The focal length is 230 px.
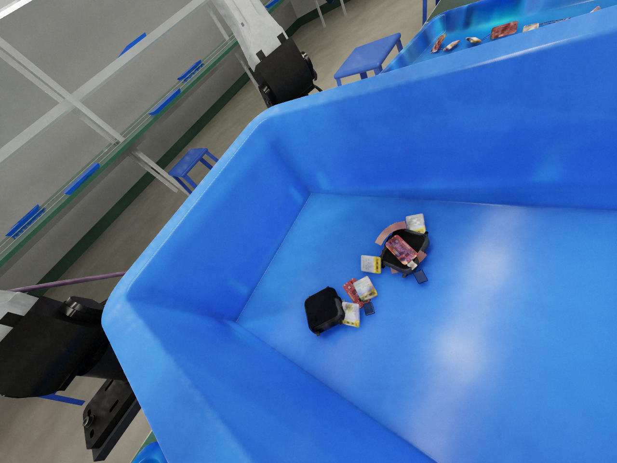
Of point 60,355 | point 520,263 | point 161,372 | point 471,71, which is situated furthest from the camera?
point 60,355

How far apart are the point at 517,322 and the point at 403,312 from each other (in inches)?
2.98

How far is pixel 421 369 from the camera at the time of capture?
0.175 meters

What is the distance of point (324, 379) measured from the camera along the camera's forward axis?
20.3cm

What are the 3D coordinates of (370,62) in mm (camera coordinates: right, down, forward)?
(319, -870, 1196)

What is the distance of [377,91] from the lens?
0.198 metres

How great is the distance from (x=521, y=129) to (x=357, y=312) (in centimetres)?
18.7

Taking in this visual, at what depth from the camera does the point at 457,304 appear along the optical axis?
0.615 ft

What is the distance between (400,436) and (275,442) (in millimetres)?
108

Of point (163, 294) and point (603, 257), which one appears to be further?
point (163, 294)

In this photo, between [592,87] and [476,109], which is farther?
[476,109]

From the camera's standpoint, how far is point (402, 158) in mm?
233

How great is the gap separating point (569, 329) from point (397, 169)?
17.6cm

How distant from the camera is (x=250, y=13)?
315 millimetres

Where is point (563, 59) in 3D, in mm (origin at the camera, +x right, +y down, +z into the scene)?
(145, -98, 132)

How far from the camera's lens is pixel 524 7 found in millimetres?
356

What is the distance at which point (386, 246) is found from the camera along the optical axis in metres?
0.230
